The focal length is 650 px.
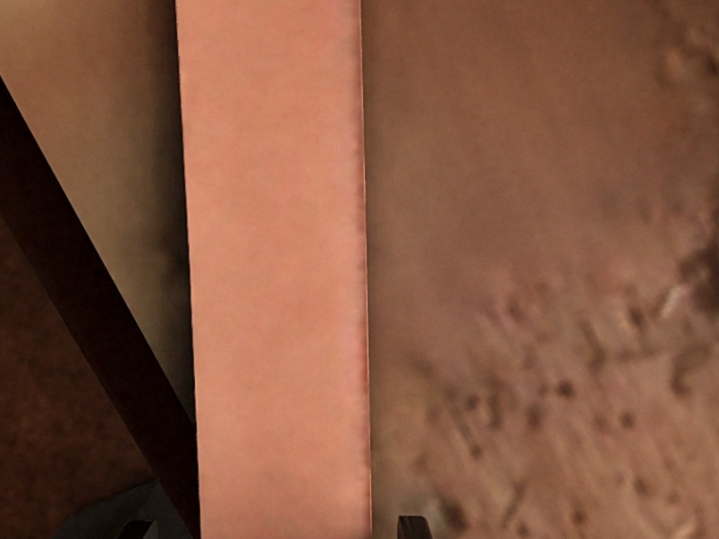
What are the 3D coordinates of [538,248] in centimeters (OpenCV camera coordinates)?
(4.3, -0.5, 15.7)

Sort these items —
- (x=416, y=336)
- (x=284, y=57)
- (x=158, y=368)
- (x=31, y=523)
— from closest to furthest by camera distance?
(x=284, y=57) < (x=416, y=336) < (x=158, y=368) < (x=31, y=523)

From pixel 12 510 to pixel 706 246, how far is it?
3.166 feet

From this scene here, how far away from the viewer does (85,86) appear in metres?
0.15

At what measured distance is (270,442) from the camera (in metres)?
0.14

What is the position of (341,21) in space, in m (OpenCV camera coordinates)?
(-0.004, -0.051, 0.135)

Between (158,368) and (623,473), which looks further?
(158,368)

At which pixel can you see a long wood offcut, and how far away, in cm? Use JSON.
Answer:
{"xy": [257, 34], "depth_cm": 13.5}

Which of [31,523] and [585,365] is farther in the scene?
[31,523]

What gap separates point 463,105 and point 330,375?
0.230 feet

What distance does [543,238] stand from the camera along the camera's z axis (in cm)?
15.7

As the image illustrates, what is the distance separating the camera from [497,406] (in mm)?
160

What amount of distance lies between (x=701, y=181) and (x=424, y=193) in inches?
2.59

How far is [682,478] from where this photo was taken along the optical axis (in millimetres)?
164

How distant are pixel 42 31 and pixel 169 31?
2.9 cm

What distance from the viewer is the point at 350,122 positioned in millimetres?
137

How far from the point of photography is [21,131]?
184 mm

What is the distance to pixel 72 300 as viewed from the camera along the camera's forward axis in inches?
7.44
